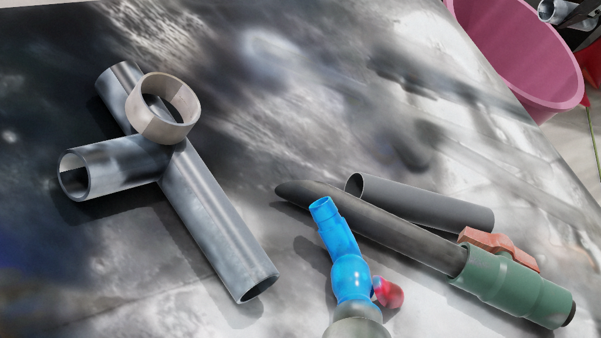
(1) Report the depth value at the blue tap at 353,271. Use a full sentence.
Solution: The camera sees the blue tap at 353,271 at a depth of 27.8 inches.
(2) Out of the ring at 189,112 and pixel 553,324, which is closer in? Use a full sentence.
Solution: In this photo, of the ring at 189,112 and pixel 553,324, the one closer to the camera is the ring at 189,112.
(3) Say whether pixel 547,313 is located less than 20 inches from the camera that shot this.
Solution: no
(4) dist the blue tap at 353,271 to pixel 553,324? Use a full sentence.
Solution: In the real scene, the blue tap at 353,271 and pixel 553,324 are separated by 7.3 inches, point to point.
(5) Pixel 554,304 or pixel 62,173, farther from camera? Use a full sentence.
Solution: In this photo, of pixel 554,304 and pixel 62,173, the more distant one is pixel 554,304.
